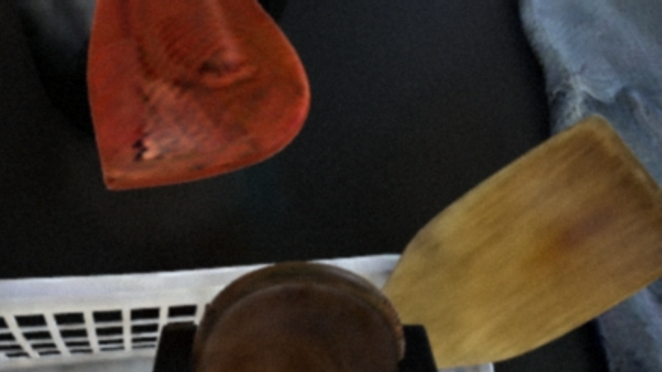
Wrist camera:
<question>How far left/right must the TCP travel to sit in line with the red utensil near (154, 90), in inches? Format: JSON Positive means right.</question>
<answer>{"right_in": -1.3}</answer>
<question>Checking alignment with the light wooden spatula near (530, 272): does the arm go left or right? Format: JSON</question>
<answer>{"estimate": "right"}</answer>
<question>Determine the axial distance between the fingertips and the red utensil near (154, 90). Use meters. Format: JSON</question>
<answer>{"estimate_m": 0.052}</answer>
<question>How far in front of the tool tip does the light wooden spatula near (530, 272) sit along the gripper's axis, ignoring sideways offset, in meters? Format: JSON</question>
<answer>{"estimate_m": 0.094}</answer>
